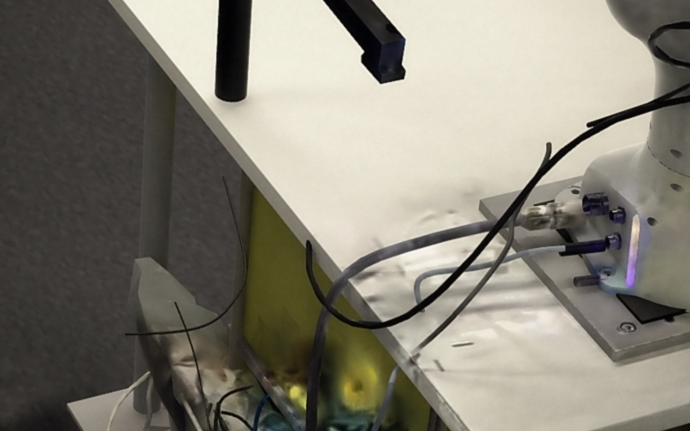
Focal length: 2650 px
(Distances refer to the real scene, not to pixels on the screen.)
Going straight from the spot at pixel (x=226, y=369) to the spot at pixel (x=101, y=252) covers 2.9 feet.
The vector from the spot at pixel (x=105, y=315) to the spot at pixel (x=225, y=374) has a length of 2.6 feet.
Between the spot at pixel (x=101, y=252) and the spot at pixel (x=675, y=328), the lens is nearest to the spot at pixel (x=675, y=328).
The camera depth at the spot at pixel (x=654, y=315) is 8.1 feet.
